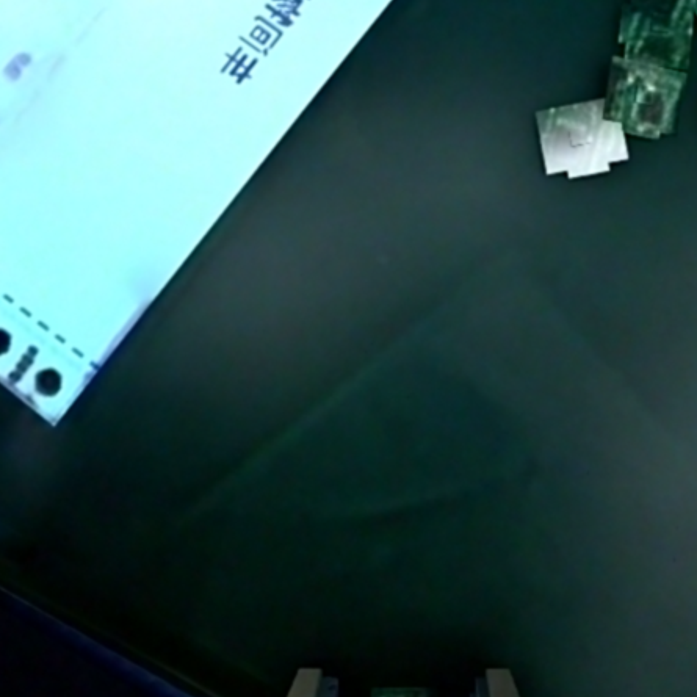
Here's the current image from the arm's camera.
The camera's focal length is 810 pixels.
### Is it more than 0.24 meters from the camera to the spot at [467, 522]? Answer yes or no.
No.

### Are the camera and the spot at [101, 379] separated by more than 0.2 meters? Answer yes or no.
No.

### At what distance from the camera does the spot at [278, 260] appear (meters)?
Approximately 0.163 meters.

